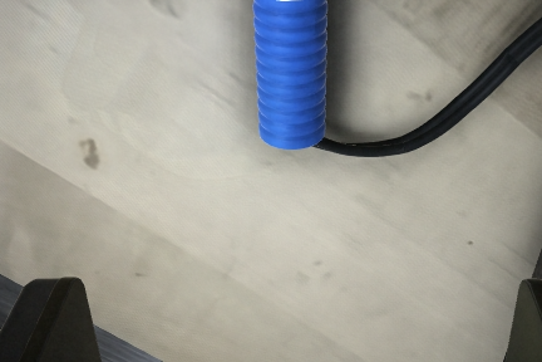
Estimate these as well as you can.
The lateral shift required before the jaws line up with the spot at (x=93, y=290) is 0.07 meters left.
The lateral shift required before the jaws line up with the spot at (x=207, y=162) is 0.03 meters left.
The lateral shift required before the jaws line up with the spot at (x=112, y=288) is 0.06 meters left.
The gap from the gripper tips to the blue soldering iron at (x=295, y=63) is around 0.08 meters.
